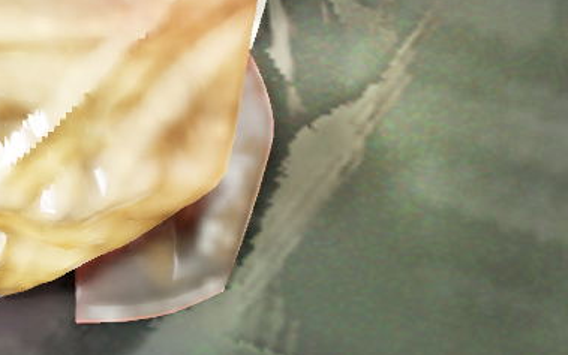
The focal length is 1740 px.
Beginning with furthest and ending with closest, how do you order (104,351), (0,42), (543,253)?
(543,253)
(104,351)
(0,42)

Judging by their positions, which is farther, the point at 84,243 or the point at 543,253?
the point at 543,253

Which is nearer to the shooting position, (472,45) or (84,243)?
(84,243)

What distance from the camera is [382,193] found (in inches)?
22.63

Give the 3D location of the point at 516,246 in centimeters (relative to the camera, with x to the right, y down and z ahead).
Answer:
(7.5, 2.2, 56.5)

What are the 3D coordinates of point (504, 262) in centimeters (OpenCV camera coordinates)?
(7.0, 2.7, 56.1)

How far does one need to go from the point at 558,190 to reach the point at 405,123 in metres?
0.056

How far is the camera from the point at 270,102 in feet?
1.954

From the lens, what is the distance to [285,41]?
2.013ft

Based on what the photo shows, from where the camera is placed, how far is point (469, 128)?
595 millimetres

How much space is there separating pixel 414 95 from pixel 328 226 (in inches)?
2.57

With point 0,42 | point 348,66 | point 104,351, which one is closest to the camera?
point 0,42

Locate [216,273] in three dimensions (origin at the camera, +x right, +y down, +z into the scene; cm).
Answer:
(-2.1, 3.0, 54.7)

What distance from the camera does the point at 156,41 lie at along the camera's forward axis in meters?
0.505

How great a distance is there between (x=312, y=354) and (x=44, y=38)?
12.8 cm

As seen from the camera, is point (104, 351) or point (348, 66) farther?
point (348, 66)

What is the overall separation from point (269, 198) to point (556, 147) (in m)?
0.100

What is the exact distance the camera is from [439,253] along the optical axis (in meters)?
0.561

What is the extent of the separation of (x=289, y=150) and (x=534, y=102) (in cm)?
8.8

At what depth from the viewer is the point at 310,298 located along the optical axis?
0.547m

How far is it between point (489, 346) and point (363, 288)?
0.142 ft

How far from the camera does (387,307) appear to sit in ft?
1.795

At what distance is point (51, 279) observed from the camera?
530mm
